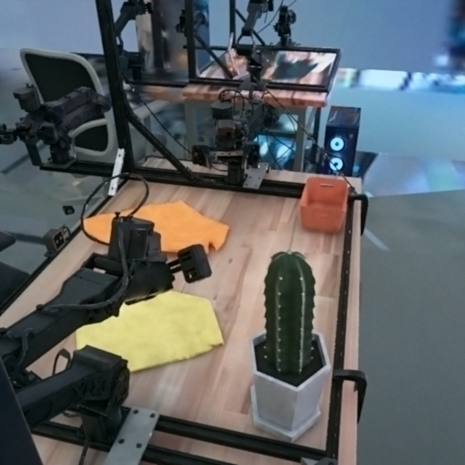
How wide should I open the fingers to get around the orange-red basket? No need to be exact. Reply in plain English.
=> I'd say 14 centimeters.
